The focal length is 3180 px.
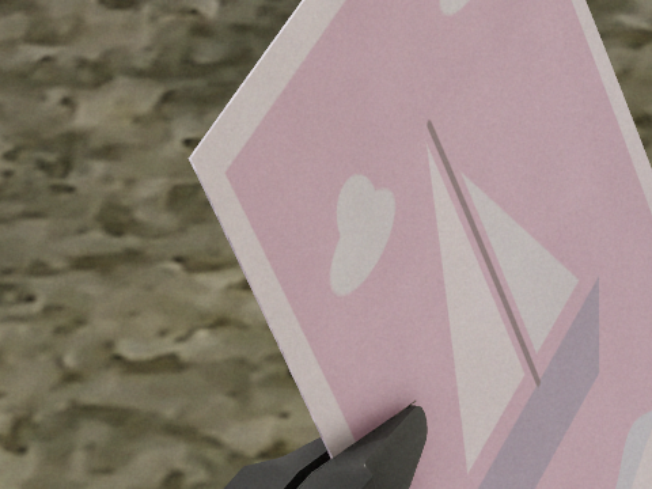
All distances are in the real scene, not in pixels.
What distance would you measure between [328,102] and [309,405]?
54mm

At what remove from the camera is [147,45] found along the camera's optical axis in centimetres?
95.5

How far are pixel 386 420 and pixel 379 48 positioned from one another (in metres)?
0.068

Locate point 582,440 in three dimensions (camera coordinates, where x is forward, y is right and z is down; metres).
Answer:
(0.648, 0.052, 0.040)

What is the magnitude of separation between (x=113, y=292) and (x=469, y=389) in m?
0.290

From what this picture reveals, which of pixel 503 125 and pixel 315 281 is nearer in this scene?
pixel 315 281

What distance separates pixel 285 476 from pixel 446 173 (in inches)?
2.82

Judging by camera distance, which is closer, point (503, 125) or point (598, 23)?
point (503, 125)

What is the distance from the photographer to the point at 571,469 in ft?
2.115

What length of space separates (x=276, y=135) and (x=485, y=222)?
0.072 meters

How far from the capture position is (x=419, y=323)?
0.593 metres

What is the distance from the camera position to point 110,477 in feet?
2.754

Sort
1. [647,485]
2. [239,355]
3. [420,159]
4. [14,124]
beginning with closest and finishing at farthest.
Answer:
[420,159]
[647,485]
[239,355]
[14,124]

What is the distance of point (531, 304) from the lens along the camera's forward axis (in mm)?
628

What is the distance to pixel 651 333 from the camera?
0.672 meters

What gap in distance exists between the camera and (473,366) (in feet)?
2.002

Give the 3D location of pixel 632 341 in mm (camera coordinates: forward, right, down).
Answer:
(665, 64, 20)

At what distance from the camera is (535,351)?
630 mm

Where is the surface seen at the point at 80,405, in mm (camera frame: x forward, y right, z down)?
(857, -66, 43)

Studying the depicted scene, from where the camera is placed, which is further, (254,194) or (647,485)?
(647,485)

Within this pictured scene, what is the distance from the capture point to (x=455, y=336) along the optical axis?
604mm

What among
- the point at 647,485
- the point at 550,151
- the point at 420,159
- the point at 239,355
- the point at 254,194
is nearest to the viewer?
the point at 254,194

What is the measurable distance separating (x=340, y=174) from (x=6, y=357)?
315 mm
